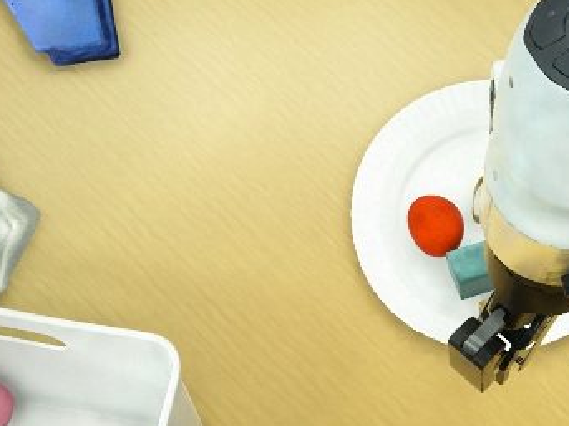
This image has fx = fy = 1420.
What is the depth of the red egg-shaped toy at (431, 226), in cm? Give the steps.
Real span: about 4.2 cm
Opposite edges: (411, 237), (460, 212)
Span in pixels = sqrt((460 - 411)^2 + (237 - 212)^2) = 55 px
Distance from the camera = focal length * real span / span in pixels = 1420 * 4.2 / 55 = 108.4 cm
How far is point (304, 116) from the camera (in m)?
1.154
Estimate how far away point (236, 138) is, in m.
1.151
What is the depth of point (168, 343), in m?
0.915
